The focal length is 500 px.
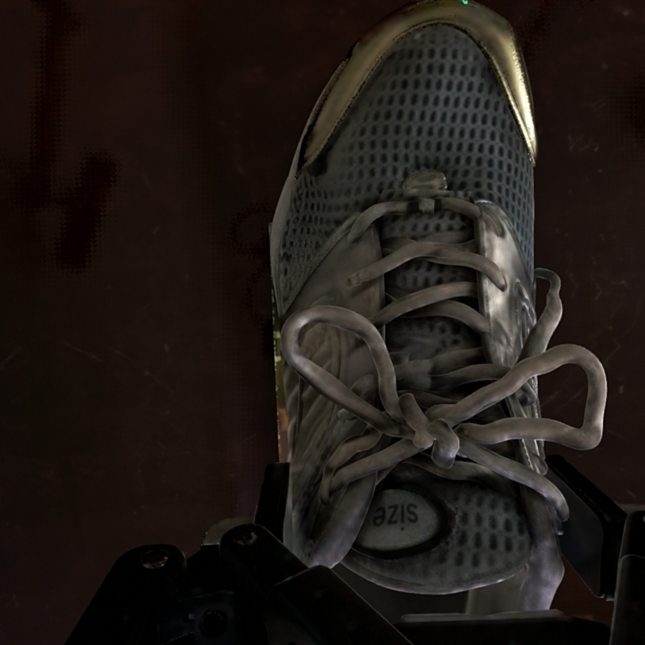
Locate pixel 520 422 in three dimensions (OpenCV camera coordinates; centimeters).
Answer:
(4.7, 2.4, 12.0)

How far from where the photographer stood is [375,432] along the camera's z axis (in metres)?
0.129

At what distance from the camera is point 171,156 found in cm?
25.4

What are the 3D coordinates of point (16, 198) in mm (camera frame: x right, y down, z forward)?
(-155, -63, 255)

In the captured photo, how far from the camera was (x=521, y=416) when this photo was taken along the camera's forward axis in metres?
0.134

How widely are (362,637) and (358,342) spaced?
8.5cm

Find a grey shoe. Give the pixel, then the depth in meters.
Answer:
(380, 371), 0.127 meters

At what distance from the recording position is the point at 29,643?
0.288 m

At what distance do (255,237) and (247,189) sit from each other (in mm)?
24

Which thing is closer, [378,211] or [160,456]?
[378,211]

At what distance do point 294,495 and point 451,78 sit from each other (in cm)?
14.6

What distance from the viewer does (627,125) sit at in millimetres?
258

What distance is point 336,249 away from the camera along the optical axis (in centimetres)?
16.7

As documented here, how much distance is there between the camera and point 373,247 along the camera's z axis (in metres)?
0.157

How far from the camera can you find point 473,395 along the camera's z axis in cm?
11.8

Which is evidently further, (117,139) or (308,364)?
(117,139)

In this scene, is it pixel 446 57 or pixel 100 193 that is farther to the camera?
pixel 100 193

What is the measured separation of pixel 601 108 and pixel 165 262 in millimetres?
237
